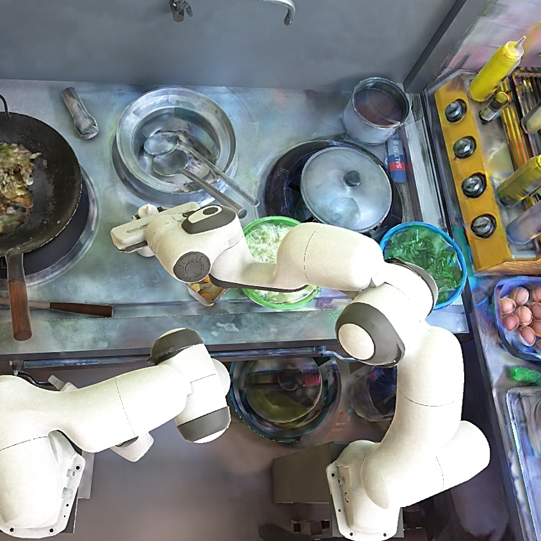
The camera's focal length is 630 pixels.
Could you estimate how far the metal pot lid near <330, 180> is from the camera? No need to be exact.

5 feet

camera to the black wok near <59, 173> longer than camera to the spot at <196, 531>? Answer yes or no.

no

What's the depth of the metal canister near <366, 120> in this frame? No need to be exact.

6 feet

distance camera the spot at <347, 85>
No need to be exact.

6 feet

